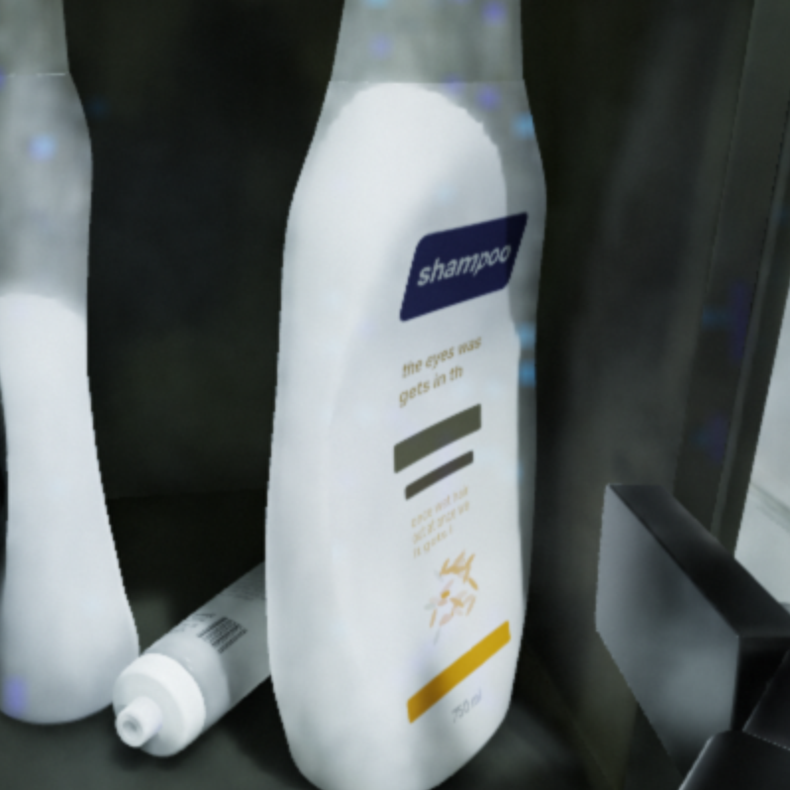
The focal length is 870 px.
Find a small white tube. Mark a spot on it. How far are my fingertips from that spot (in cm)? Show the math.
Where the fingertips would meet: pixel (281, 516), depth ≈ 13.0 cm
Small white tube: pixel (220, 630), depth ≈ 27.2 cm
Ahead = object depth − fingertip depth = 27.2 − 13.0 = 14.2 cm
Right of the fingertips ≈ -2.3 cm
Down from the fingertips ≈ 6.4 cm
Distance = √(ahead² + right² + down²) = √(14.2² + (-2.3)² + 6.4²) = 15.7 cm
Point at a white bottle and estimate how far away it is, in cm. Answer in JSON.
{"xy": [416, 567], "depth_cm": 23.5}
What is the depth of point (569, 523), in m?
0.27
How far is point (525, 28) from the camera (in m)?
0.29
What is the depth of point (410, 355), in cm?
21.8
